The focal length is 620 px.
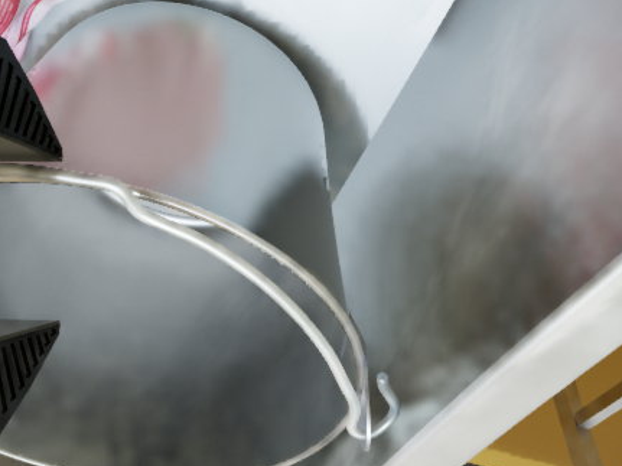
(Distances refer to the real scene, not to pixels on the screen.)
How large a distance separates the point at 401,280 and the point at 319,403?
3.17 inches

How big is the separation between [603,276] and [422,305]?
0.103 meters

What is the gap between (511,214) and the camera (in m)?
0.222

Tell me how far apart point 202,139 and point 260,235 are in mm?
52

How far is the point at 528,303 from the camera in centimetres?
19.6

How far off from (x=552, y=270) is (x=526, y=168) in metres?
0.048

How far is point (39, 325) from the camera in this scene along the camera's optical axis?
18.1 centimetres

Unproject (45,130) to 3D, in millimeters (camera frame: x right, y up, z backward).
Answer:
(-79, 30, -185)

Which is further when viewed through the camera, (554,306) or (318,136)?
(318,136)

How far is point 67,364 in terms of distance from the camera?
373mm

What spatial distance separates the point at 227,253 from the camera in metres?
0.202

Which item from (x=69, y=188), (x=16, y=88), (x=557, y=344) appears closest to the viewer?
(x=16, y=88)

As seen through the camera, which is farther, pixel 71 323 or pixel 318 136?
pixel 71 323

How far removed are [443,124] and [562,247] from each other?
13.2 centimetres

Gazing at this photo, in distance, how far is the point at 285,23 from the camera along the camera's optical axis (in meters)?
0.365

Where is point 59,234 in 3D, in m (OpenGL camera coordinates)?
(-0.167, -0.001, -0.410)

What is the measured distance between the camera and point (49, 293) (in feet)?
1.270

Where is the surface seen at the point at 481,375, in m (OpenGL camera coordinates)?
(0.057, -0.048, -0.207)

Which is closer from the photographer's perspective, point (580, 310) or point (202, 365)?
point (580, 310)

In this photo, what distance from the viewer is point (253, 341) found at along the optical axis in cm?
39.0

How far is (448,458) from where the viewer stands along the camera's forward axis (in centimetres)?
24.1

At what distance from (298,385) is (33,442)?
0.150 metres

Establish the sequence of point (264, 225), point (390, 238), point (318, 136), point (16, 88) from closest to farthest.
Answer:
point (16, 88) → point (264, 225) → point (390, 238) → point (318, 136)
